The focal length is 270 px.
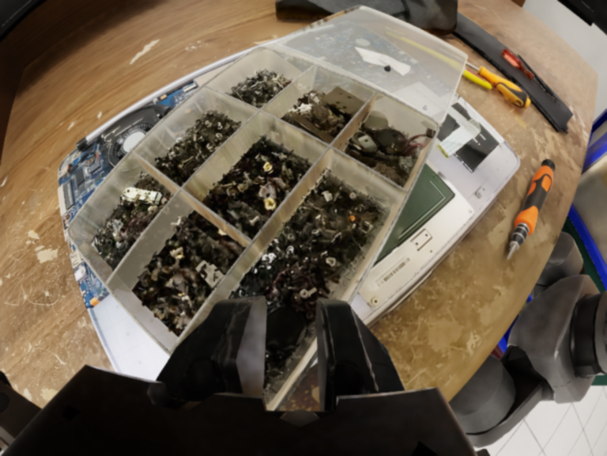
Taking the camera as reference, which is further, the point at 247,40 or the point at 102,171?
the point at 247,40

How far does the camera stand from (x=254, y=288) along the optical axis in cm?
12.2

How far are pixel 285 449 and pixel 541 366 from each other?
0.31 meters

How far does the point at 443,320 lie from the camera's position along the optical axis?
142mm

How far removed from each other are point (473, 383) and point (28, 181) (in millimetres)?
495

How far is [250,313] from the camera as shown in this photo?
0.07 meters

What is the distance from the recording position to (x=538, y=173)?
17.3 centimetres

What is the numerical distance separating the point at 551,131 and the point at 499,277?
0.24 m

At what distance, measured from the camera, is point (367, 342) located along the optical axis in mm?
61

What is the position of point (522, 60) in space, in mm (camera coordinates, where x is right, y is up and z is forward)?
(352, 268, 272)

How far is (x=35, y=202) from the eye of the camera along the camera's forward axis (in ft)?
0.53

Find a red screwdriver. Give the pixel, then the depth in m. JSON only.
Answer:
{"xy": [505, 55], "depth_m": 0.258}

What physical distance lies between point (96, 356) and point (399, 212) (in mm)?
199

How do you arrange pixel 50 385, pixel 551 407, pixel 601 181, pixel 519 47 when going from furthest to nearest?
pixel 551 407, pixel 519 47, pixel 601 181, pixel 50 385

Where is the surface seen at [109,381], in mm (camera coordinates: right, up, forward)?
(-17, -14, 17)

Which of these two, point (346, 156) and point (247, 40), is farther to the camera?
point (247, 40)

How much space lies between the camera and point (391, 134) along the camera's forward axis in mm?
159

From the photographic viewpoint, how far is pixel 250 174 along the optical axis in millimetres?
150
